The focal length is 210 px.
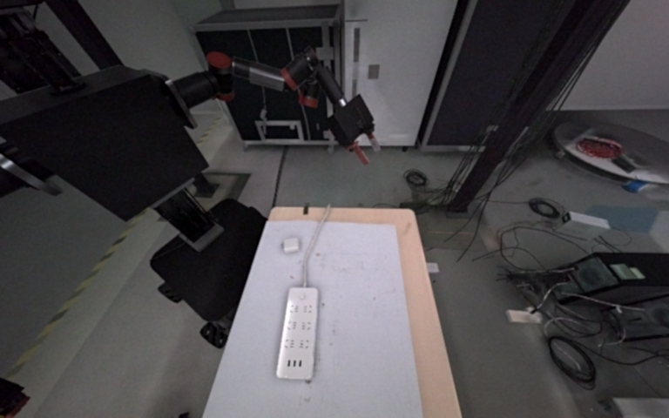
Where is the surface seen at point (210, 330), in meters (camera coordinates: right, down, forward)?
(-0.609, 0.596, 1.008)

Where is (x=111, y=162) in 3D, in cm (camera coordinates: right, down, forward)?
(-57.0, -11.9, 52.6)

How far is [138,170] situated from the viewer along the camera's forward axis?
0.578 meters

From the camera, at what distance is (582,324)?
1085 millimetres

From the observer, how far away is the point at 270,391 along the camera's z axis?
502mm

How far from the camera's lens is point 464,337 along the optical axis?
1088 mm

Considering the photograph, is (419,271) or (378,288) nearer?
(378,288)

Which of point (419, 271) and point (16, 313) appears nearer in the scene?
point (419, 271)

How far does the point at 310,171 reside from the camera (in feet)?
6.457

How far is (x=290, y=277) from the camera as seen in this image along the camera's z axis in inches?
26.66

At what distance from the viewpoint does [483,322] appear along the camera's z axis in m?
1.126

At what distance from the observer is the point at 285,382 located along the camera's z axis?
511 millimetres

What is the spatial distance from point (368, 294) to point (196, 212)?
97.7 cm

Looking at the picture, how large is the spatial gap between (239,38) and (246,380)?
1890mm

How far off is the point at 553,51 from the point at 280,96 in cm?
161.6

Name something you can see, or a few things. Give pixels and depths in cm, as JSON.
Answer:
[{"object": "white power strip", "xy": [304, 306], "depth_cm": 59.3}]

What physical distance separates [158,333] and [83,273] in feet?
2.681

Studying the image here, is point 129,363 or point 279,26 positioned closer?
point 129,363
